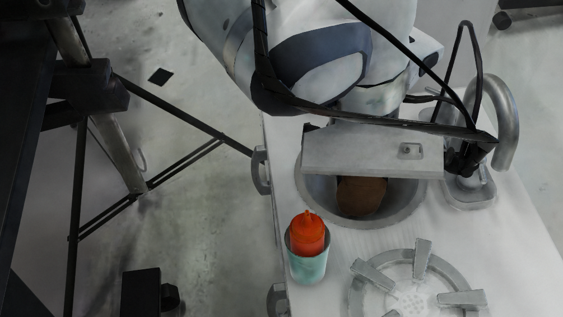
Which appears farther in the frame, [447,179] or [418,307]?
[447,179]

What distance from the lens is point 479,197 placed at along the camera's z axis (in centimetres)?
64.3

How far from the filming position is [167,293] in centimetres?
101.5

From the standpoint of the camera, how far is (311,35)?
0.412 metres

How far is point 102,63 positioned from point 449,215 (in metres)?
0.429

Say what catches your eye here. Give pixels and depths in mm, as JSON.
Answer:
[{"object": "teal container", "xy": [301, 270], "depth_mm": 568}, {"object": "grey burner grate", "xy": [420, 315], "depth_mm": 561}, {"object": "faucet", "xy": [502, 163], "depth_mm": 563}]

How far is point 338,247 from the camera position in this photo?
24.64 inches

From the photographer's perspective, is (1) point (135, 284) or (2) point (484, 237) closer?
(2) point (484, 237)

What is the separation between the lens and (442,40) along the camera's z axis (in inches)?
27.88

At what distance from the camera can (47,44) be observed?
0.387m

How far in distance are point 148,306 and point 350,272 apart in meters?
0.516

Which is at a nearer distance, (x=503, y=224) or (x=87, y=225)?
(x=503, y=224)

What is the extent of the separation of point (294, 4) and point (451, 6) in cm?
32.7

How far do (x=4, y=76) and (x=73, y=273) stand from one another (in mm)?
714

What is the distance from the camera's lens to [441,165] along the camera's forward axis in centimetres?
50.0

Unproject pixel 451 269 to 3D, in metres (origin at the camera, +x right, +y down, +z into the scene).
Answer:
(0.181, 0.118, 0.591)

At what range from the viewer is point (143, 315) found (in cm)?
96.2

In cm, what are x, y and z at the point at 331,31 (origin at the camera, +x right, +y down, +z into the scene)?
(3.8, -9.8, 41.8)
